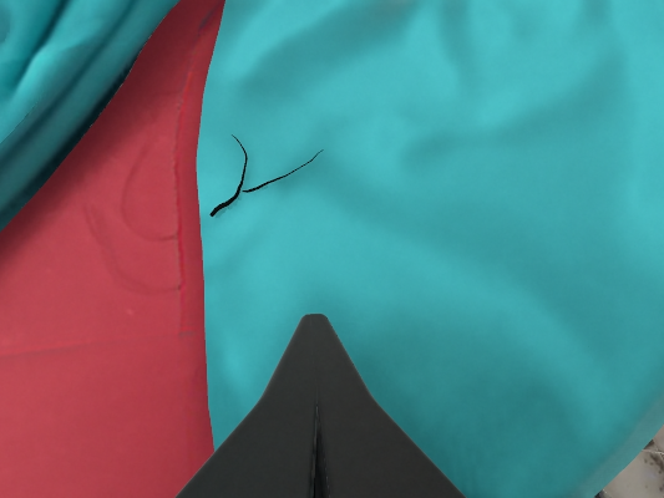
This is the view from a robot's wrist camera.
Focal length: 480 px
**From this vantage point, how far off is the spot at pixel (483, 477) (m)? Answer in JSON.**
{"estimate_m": 0.102}

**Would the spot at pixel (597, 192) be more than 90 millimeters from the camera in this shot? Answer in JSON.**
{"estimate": true}

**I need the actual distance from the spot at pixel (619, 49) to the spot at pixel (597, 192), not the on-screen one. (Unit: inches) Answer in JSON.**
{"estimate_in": 1.9}

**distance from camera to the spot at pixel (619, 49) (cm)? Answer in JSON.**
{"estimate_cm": 14.6}

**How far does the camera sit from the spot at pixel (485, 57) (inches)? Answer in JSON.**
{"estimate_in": 5.7}

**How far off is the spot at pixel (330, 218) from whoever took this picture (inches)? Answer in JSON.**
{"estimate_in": 5.0}

